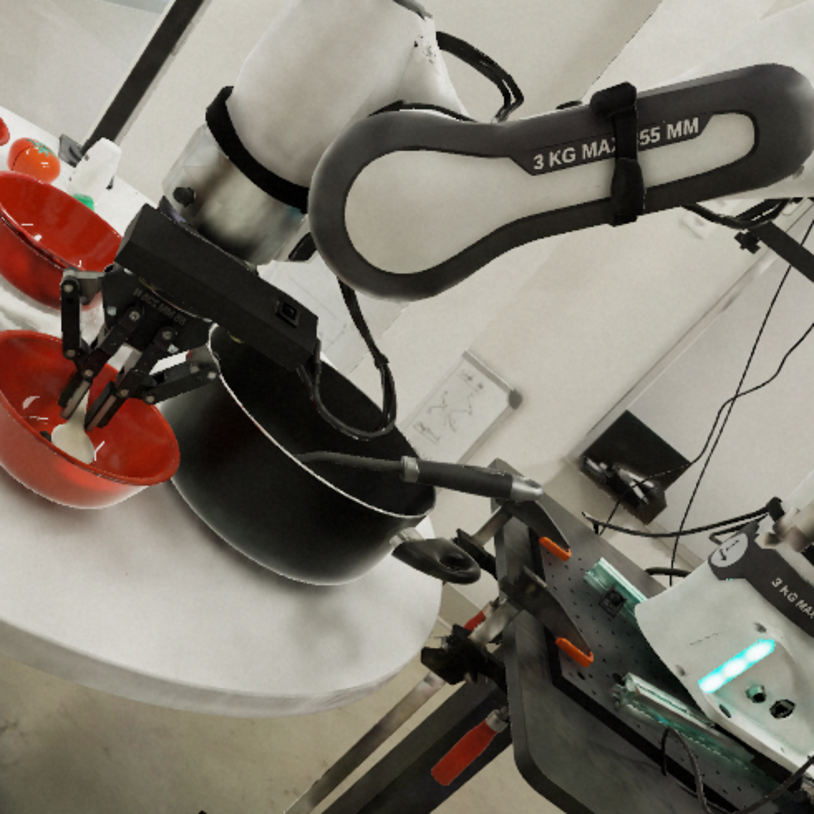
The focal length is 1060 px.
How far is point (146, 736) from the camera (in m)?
1.759
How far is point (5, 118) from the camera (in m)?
1.296
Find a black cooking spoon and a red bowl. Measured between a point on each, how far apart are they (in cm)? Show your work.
Black cooking spoon: at (421, 474), depth ≈ 92.3 cm
Red bowl: at (15, 251), depth ≈ 91.7 cm
Offset in the image plane ≈ 40.1 cm
Depth offset = 92.3 − 91.7 = 0.6 cm
Total distance = √(offset in the image plane² + depth offset²) = √(40.1² + 0.6²) = 40.1 cm
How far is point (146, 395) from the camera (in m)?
0.750
